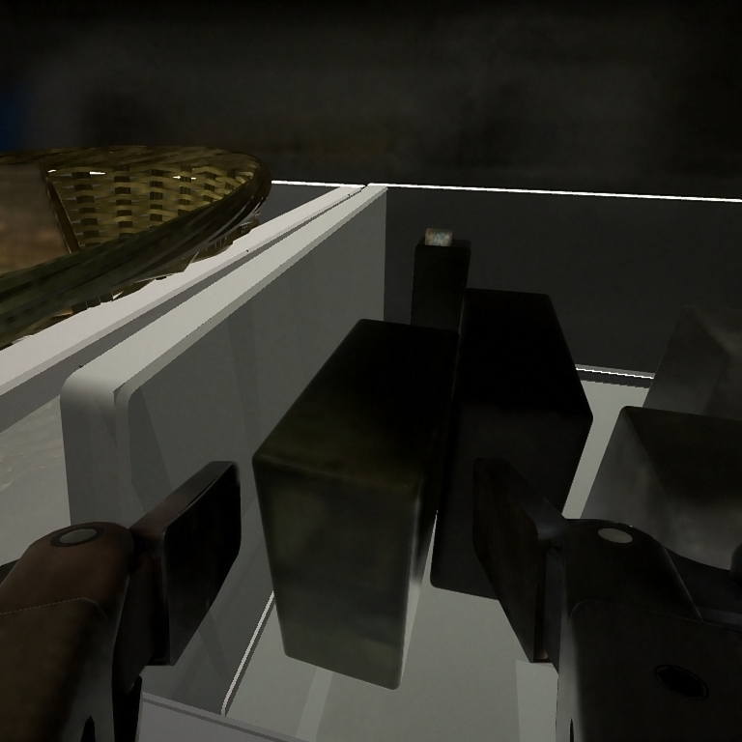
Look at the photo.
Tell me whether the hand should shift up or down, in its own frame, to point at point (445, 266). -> To aim directly at point (445, 266), the end effector must shift, in its own frame, up.
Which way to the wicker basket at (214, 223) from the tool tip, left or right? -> Left, that's it.
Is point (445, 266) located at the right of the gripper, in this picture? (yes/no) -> yes
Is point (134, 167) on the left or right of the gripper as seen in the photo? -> Left for point (134, 167).
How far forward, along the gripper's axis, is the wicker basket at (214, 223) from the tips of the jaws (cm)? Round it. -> 3 centimetres forward.
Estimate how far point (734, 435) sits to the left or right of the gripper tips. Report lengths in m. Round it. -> It's 0.13 metres right.
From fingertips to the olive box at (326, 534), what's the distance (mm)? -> The fingertips are 18 millimetres from the olive box at (326, 534).
